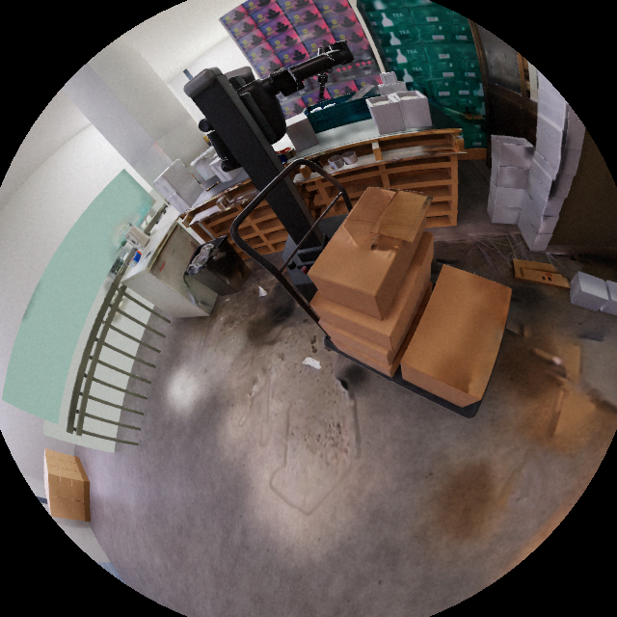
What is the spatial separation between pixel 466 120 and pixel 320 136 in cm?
166.0

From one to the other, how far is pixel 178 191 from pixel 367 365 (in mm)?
1851

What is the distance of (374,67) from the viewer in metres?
1.110

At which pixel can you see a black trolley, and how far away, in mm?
(466, 411), 774 mm

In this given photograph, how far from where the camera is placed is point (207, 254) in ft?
5.786

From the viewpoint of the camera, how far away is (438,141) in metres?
0.954

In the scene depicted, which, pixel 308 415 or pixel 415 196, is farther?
pixel 308 415

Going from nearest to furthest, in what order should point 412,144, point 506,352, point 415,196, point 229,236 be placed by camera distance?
1. point 415,196
2. point 506,352
3. point 412,144
4. point 229,236

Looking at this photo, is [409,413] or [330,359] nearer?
[409,413]

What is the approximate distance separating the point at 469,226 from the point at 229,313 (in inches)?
84.41

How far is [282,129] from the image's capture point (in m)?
0.859

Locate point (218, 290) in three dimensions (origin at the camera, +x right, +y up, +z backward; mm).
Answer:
(-850, 168, -2034)

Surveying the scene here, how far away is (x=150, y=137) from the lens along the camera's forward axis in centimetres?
141.3

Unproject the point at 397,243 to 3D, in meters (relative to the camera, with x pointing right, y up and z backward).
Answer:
(0.267, 0.194, -0.628)

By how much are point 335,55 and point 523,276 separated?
1.601 m

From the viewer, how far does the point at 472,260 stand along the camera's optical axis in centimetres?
124.9

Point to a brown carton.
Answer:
[396, 221]

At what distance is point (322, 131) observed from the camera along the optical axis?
1.296m

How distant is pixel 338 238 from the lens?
736mm
